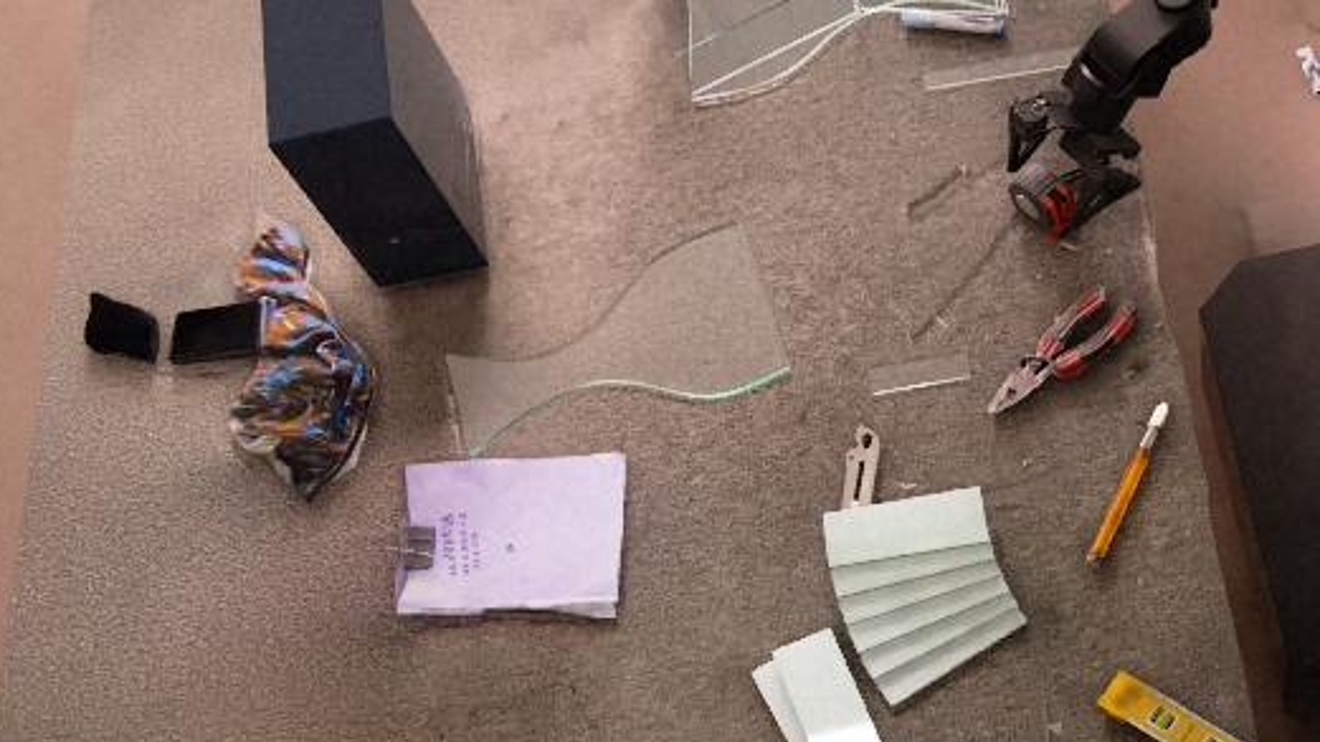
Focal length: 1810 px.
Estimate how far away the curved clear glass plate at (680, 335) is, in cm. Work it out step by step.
True size ≈ 37.0 cm
Edge pixels: (456, 401), (767, 297)
Size in the image = √((767 − 456)² + (401 − 297)²) = 328 px
Depth = focal length × true size / size in the image = 1810 × 37.0 / 328 = 204.2 cm
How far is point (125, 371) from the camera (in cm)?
227.2
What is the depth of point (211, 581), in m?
2.08
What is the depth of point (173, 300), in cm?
229.7
